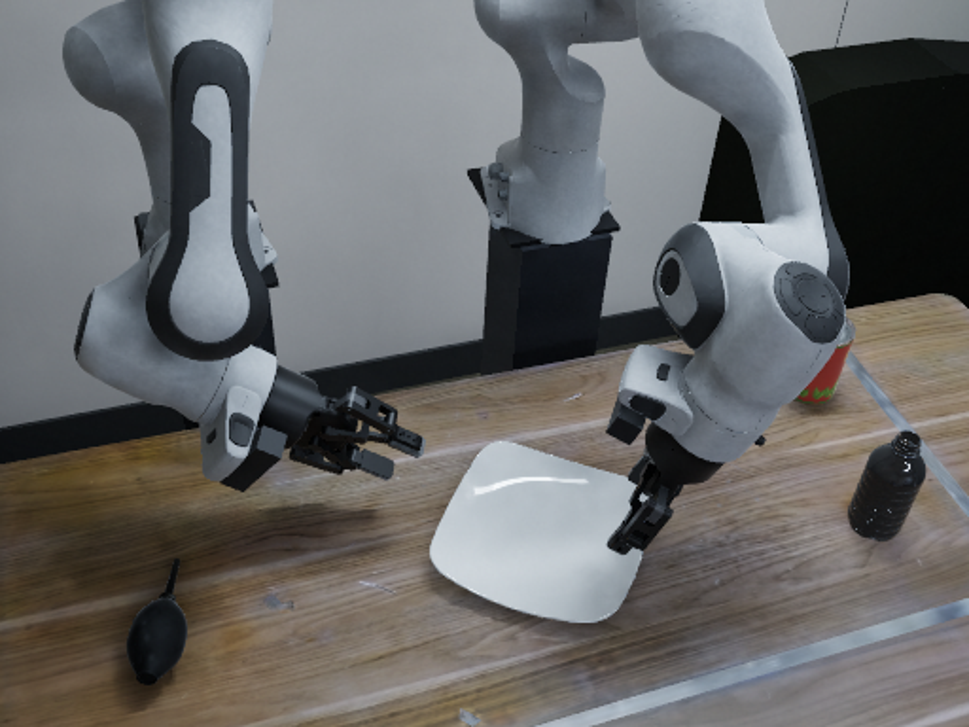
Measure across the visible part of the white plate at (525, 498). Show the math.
Actual size ≈ 21.0 cm
Edges: (448, 507), (639, 564)
Size in the image = √((639 − 448)² + (564 − 507)²) = 199 px
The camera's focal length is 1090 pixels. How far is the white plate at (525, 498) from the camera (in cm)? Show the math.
Depth = focal length × actual size ÷ size in the image = 1090 × 21.0 ÷ 199 = 115.0 cm
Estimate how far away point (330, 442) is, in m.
1.091
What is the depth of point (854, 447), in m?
1.286
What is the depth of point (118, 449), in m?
1.231
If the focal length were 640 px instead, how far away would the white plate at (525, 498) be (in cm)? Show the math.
Depth = focal length × actual size ÷ size in the image = 640 × 21.0 ÷ 199 = 67.5 cm
